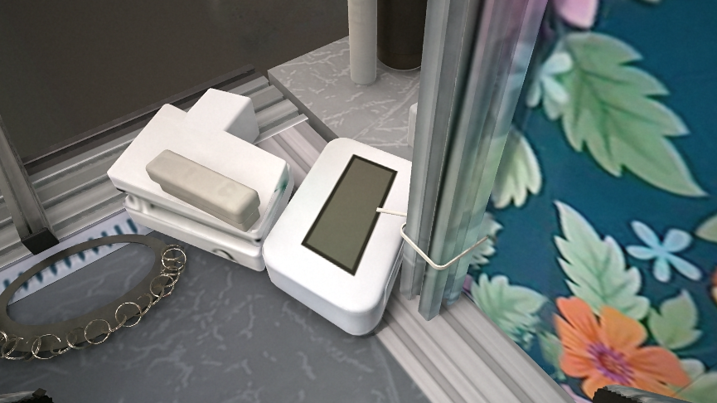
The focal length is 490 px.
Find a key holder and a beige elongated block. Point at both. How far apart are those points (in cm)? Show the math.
Key holder: pixel (128, 306), depth ≈ 35.9 cm
Beige elongated block: pixel (242, 204), depth ≈ 32.7 cm
Gap across the image ≈ 11.8 cm
Depth gap = 35.9 - 32.7 = 3.2 cm
Total distance = sqrt(gap across the image^2 + depth gap^2) = sqrt(11.8^2 + 3.2^2) = 12.2 cm
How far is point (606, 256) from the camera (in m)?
0.235
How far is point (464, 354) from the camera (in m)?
0.339
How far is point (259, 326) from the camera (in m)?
0.351
